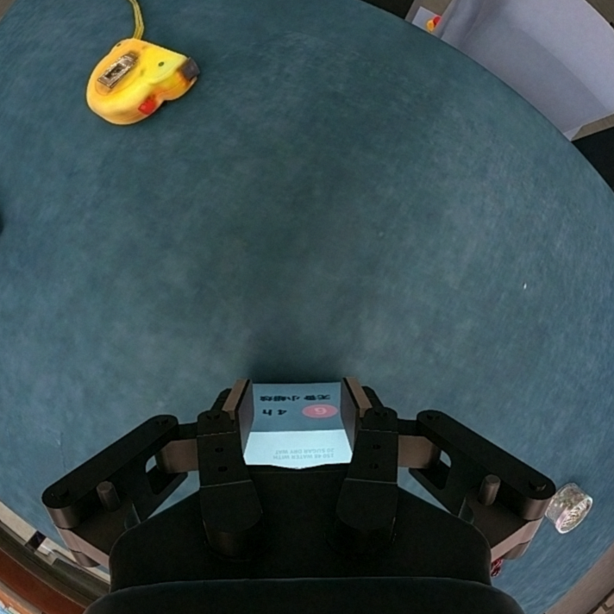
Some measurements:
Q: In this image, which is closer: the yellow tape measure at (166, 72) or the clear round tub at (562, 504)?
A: yellow tape measure
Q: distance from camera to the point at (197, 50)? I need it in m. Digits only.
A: 0.19
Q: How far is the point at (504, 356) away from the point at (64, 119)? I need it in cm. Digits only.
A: 44
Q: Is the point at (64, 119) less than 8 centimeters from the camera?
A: no
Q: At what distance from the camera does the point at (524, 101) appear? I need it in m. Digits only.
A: 0.20
